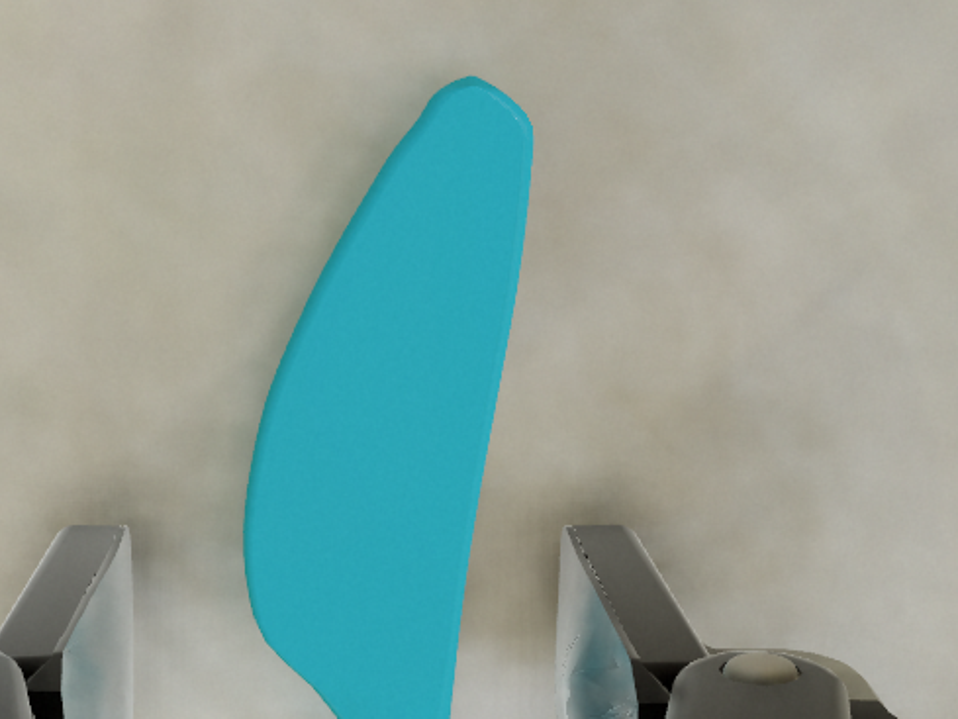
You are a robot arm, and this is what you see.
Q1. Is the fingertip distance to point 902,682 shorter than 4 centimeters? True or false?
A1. false

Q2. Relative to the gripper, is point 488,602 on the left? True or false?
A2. false

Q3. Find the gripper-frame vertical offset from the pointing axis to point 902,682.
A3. down by 1.1 centimeters

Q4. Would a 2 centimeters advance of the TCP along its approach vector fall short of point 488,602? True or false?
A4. false

